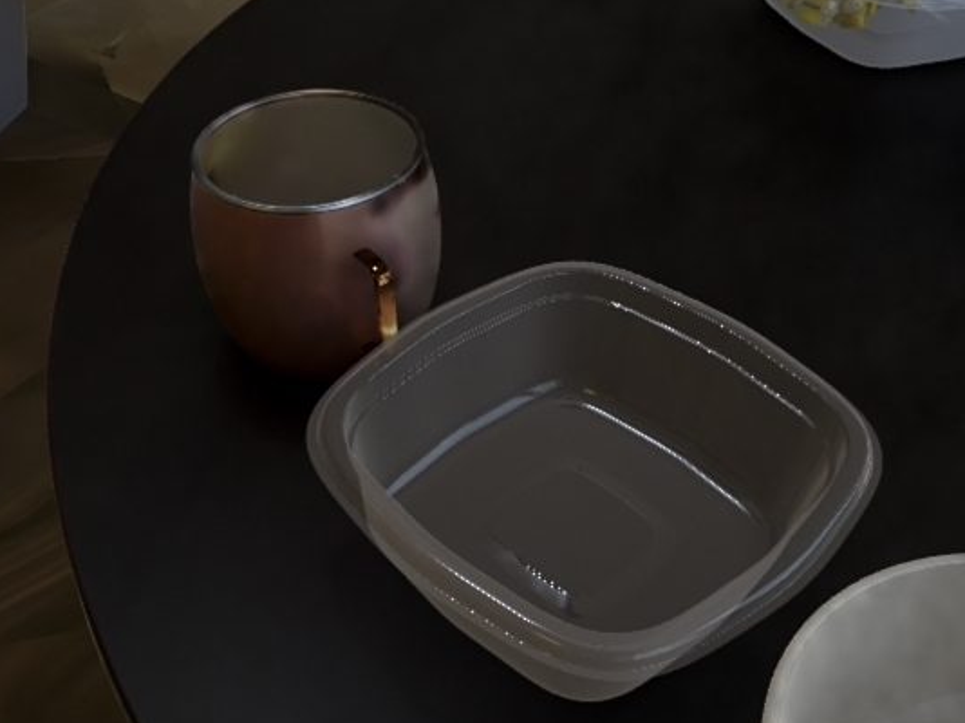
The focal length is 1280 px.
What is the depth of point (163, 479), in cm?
50.9
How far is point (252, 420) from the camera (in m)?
0.534
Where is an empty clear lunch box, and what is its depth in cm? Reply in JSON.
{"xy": [568, 422], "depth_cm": 53.0}
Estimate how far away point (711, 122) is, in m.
0.707
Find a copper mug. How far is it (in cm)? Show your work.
Location: (331, 163)
Edge pixels: (315, 88), (315, 380)
Apparent span = 380 − 88 = 292 px
Physical span ≈ 12.3 cm
Distance from the camera = focal length × physical span ÷ apparent span = 1280 × 12.3 ÷ 292 = 53.9 cm
